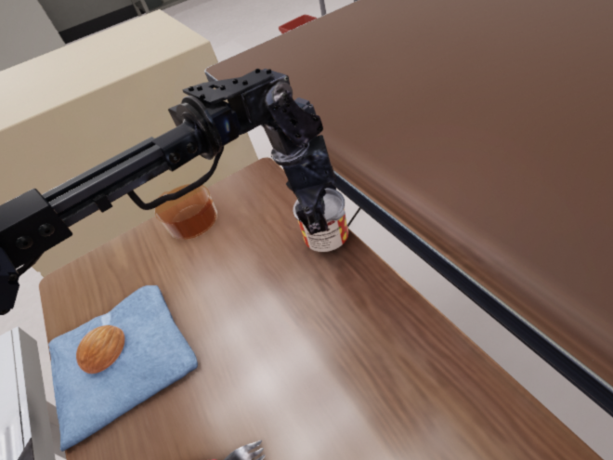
point <197, 252> vs the blue napkin seen at <149, 354> farther: Point <197, 252>.
depth of point <598, 181>: 379 mm.
point <477, 423> observed depth: 355 mm.
point <172, 413> depth (from camera): 424 mm.
distance from camera to point <249, 265>: 543 mm.
